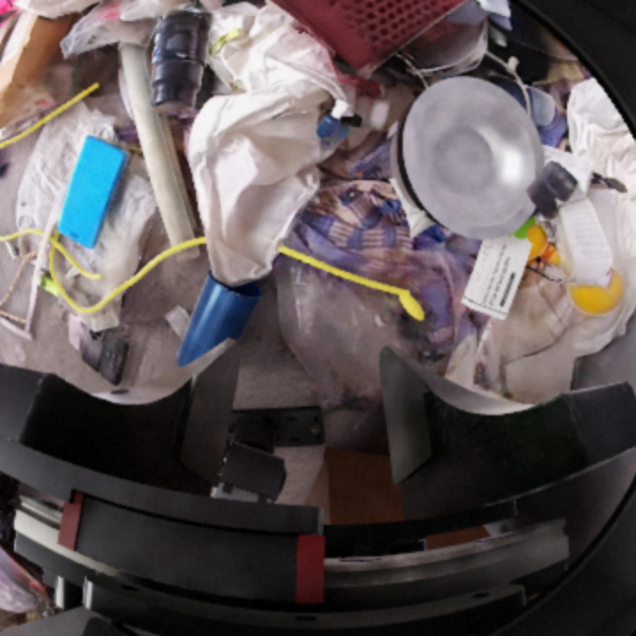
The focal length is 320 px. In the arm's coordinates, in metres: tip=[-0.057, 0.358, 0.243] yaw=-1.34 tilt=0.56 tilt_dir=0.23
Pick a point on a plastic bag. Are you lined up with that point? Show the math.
Plastic bag: at (94, 22)
Spot straight below the gripper: (310, 257)
Offset right in the picture ≈ -0.265 m
Offset up in the picture ≈ 0.308 m
Picture right, in the arm's axes = (cos(yaw), sin(yaw)) = (cos(-1.34), sin(-1.34)) = (0.229, -0.973)
Picture up, in the arm's axes = (-sin(yaw), cos(yaw)) = (0.973, 0.229)
Move = offset right × picture right + offset up × picture up = -0.265 × (0.229, -0.973) + 0.308 × (0.973, 0.229) = (0.239, 0.328) m
New position = tip + move = (-0.057, 0.358) + (0.239, 0.328) = (0.182, 0.686) m
Length of the move = √(0.239² + 0.328²) = 0.406 m
Lined up (within 0.02 m)? 0.406 ≥ 0.02, so no
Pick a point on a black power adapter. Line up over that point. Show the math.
Black power adapter: at (553, 188)
Spot straight below the gripper: (310, 257)
Offset right in the picture ≈ 0.221 m
Offset up in the picture ≈ 0.099 m
Picture right, in the arm's axes = (cos(yaw), sin(yaw)) = (cos(-1.34), sin(-1.34)) = (0.229, -0.973)
Picture up, in the arm's axes = (-sin(yaw), cos(yaw)) = (0.973, 0.229)
Move = offset right × picture right + offset up × picture up = 0.221 × (0.229, -0.973) + 0.099 × (0.973, 0.229) = (0.147, -0.192) m
New position = tip + move = (-0.057, 0.358) + (0.147, -0.192) = (0.090, 0.166) m
Length of the move = √(0.147² + (-0.192)²) = 0.242 m
Lined up before the move (within 0.02 m)? 0.242 ≥ 0.02, so no
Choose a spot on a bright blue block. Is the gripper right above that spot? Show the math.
Bright blue block: at (101, 174)
Spot straight below the gripper: (310, 257)
Offset right in the picture ≈ -0.265 m
Offset up in the picture ≈ 0.112 m
Picture right, in the arm's axes = (cos(yaw), sin(yaw)) = (cos(-1.34), sin(-1.34)) = (0.229, -0.973)
Picture up, in the arm's axes = (-sin(yaw), cos(yaw)) = (0.973, 0.229)
Move = offset right × picture right + offset up × picture up = -0.265 × (0.229, -0.973) + 0.112 × (0.973, 0.229) = (0.048, 0.283) m
New position = tip + move = (-0.057, 0.358) + (0.048, 0.283) = (-0.009, 0.641) m
Length of the move = √(0.048² + 0.283²) = 0.287 m
Lined up (within 0.02 m)? 0.287 ≥ 0.02, so no
